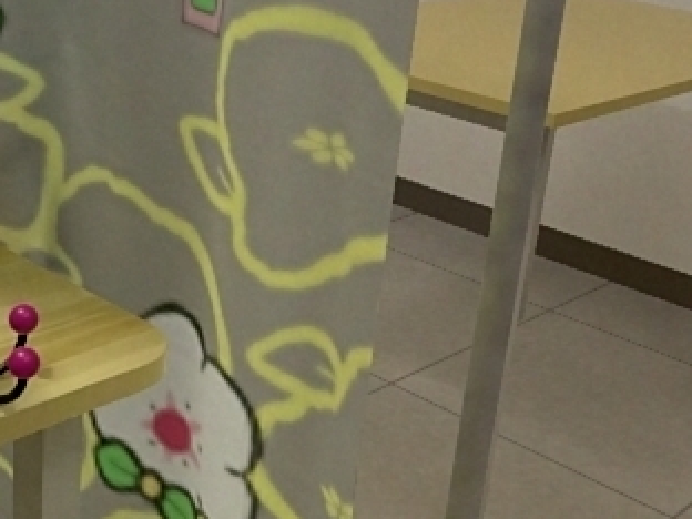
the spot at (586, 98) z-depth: 1.67 m
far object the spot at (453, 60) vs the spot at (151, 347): the spot at (453, 60)
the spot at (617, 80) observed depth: 1.80 m
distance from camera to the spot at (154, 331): 0.85 m
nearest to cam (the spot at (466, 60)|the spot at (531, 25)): the spot at (531, 25)
